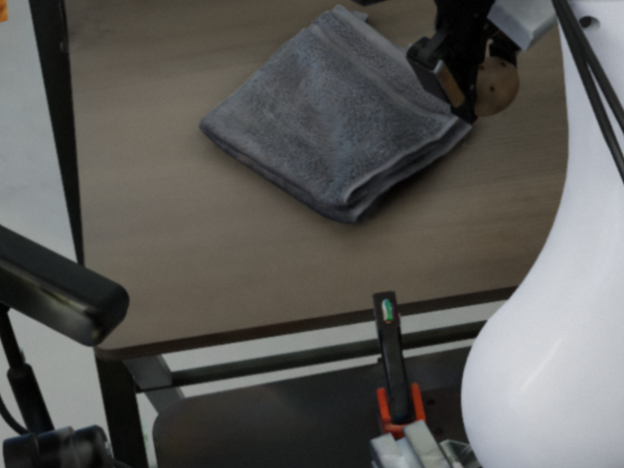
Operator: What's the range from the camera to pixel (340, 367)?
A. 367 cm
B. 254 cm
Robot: B
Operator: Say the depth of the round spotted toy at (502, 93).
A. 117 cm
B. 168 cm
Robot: B
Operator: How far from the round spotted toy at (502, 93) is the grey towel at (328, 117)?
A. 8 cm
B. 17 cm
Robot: B
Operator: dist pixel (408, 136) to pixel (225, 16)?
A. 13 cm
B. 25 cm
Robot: B
